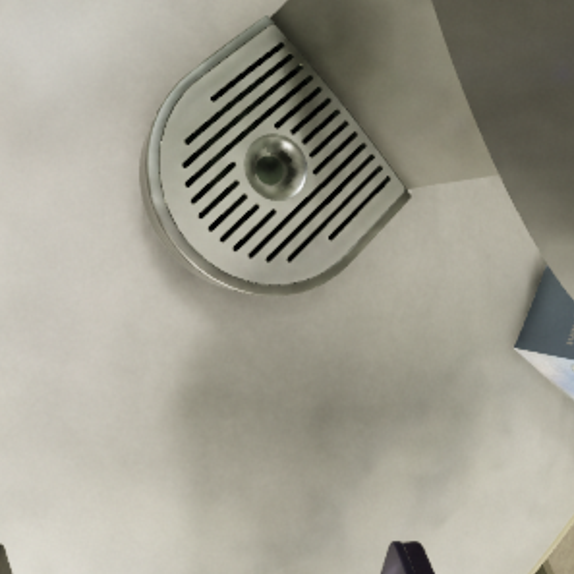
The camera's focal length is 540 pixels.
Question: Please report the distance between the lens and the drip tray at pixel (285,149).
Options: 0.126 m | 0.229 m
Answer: 0.229 m

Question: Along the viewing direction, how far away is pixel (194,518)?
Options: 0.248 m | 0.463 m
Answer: 0.248 m

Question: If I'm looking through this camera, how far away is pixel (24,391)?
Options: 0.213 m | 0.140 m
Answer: 0.213 m

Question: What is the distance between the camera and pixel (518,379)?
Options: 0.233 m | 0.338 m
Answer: 0.338 m

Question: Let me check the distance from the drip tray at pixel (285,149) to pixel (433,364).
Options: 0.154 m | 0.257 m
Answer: 0.154 m

